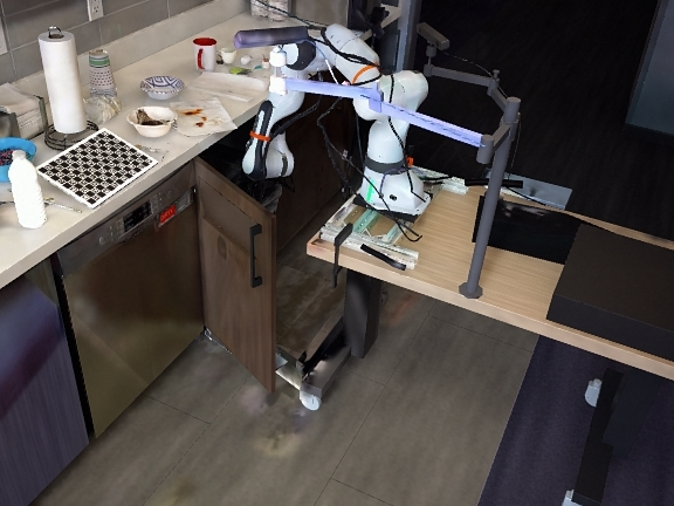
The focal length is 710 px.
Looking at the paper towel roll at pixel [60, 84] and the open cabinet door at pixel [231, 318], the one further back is the open cabinet door.
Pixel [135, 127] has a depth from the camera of 2.25 m.
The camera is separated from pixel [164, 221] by 2.21 m.
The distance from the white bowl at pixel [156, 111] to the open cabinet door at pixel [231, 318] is 0.74 m.
